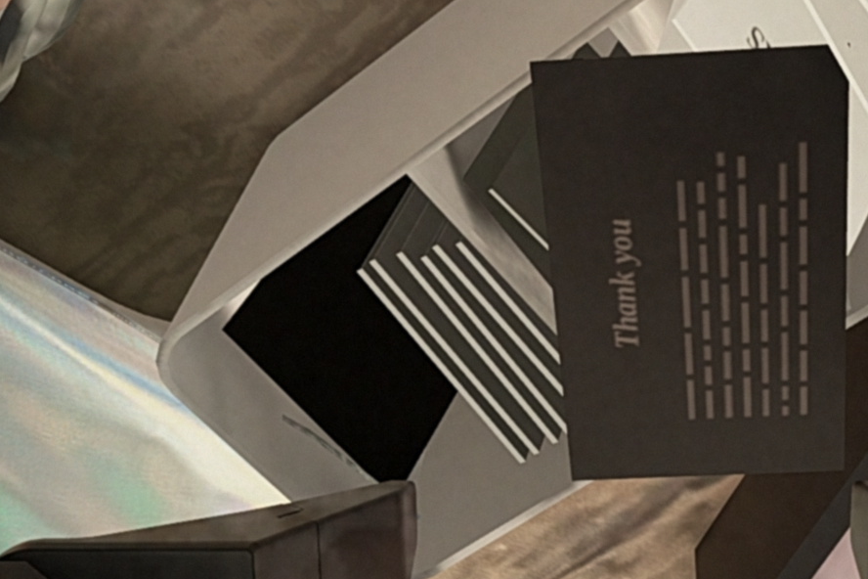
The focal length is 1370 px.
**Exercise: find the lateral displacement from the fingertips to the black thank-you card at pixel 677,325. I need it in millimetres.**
right 10 mm

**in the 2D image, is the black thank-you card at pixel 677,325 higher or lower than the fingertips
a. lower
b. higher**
b. higher

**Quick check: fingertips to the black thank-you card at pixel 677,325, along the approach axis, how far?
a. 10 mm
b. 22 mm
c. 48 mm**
c. 48 mm

